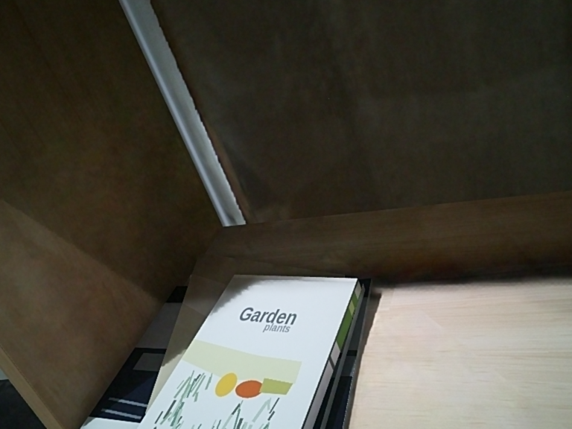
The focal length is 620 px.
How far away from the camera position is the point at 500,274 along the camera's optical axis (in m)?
0.49

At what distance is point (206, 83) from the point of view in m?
0.67

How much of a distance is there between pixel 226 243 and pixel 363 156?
7.84 inches

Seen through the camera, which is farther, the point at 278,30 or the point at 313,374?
the point at 278,30

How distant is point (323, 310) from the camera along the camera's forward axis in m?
0.48

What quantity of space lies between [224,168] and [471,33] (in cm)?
30.8

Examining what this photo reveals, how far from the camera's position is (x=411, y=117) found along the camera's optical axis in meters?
0.67

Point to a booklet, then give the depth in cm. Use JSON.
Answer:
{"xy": [131, 398], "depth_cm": 49.4}

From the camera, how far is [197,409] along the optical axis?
43.5cm

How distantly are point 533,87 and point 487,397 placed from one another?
343mm

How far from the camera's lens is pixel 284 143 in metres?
0.75

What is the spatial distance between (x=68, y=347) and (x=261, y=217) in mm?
320

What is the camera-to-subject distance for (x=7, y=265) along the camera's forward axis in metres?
0.45

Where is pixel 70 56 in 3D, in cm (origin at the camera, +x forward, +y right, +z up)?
(52.3, -18.3, 13.4)

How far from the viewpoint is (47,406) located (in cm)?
46.4

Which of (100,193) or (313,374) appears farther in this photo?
(100,193)

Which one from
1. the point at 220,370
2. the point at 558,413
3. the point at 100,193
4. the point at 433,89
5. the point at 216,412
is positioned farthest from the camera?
the point at 433,89

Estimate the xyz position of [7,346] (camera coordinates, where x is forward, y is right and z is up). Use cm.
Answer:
(43.8, -19.8, -9.4)
